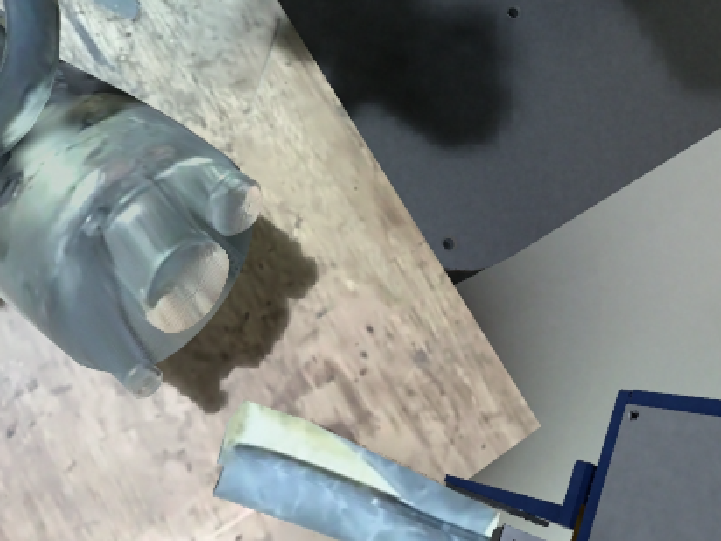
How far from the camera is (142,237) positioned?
0.236m

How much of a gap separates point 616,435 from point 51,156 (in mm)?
227

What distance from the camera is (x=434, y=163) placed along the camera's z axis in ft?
1.742

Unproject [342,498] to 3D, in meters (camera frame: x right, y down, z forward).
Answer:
(-0.008, 0.104, 0.316)

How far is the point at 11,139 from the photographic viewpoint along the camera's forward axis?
220 millimetres

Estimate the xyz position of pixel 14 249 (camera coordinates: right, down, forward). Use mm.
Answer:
(-118, -7, 235)

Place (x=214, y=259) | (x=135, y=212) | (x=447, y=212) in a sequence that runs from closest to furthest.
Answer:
(x=135, y=212), (x=214, y=259), (x=447, y=212)

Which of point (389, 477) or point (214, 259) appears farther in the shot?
point (389, 477)

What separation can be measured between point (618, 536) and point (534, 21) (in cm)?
44.7

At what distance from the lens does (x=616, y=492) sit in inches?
9.84

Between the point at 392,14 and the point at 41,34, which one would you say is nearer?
the point at 41,34

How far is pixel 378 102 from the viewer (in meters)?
0.531

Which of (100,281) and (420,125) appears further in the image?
(420,125)

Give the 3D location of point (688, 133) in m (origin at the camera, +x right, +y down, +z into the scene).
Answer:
(0.274, -0.114, 0.579)

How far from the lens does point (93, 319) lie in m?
0.238

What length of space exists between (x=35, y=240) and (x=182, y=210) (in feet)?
0.161

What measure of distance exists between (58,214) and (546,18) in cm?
46.9

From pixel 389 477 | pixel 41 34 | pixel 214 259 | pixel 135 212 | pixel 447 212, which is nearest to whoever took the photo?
pixel 41 34

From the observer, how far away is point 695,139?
58.0 centimetres

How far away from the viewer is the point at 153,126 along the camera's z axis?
0.254 metres

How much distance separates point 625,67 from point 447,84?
0.159 metres

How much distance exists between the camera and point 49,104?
9.91 inches

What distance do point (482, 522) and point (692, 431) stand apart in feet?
0.451
